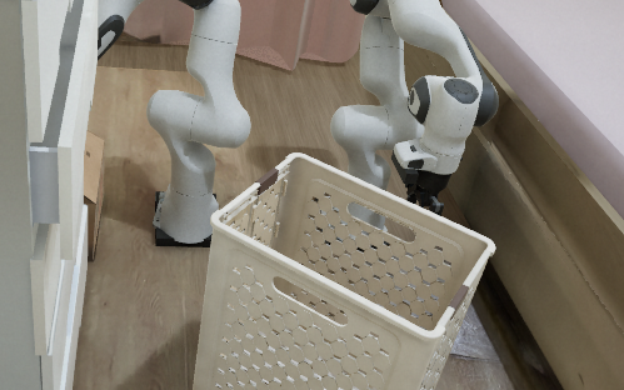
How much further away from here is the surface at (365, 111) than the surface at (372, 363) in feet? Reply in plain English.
Around 2.1ft deeper.

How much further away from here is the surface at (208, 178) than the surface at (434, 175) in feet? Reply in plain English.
Around 1.0ft deeper.

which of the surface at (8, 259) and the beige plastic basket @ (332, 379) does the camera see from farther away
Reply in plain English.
The beige plastic basket @ (332, 379) is farther.

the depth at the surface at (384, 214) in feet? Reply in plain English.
Around 4.5ft.

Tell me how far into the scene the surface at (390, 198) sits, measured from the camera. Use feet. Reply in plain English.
4.4ft, roughly.

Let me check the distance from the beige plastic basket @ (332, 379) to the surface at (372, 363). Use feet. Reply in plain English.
Roughly 0.3ft.

